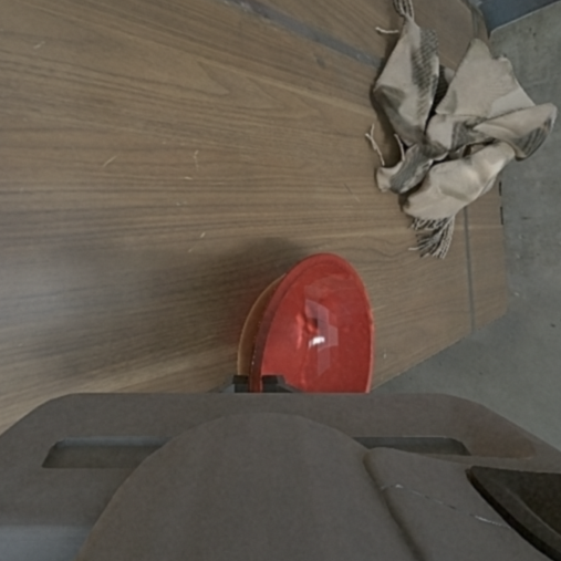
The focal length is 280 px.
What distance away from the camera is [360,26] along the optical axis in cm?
34.5

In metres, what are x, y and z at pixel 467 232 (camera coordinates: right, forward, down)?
(0.381, 0.624, -0.124)

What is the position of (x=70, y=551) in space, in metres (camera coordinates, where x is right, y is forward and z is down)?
(-0.052, 0.076, 0.061)

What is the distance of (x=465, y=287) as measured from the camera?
0.630 m

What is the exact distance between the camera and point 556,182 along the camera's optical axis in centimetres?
67.5

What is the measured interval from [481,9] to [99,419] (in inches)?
37.72

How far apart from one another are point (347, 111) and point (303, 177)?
0.133 m

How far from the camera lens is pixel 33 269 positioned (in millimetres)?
170

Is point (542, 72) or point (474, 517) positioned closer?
point (474, 517)

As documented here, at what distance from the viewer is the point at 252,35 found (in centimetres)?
24.1

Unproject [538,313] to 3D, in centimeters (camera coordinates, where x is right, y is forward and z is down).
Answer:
(59.4, 77.0, 4.4)

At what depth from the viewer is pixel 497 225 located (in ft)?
2.417

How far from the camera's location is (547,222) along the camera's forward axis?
707 mm

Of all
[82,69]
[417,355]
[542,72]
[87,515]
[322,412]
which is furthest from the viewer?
[542,72]

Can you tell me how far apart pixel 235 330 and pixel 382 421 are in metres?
0.175

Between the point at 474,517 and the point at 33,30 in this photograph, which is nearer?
the point at 474,517

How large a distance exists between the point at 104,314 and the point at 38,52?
0.194 meters

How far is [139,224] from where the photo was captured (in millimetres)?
207

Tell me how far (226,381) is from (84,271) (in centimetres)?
12.8

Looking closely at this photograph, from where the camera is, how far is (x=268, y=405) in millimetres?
138

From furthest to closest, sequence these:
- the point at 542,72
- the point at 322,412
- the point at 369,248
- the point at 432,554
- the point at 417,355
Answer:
1. the point at 542,72
2. the point at 417,355
3. the point at 369,248
4. the point at 322,412
5. the point at 432,554

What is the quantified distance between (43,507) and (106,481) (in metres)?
0.015

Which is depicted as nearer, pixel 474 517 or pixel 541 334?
pixel 474 517
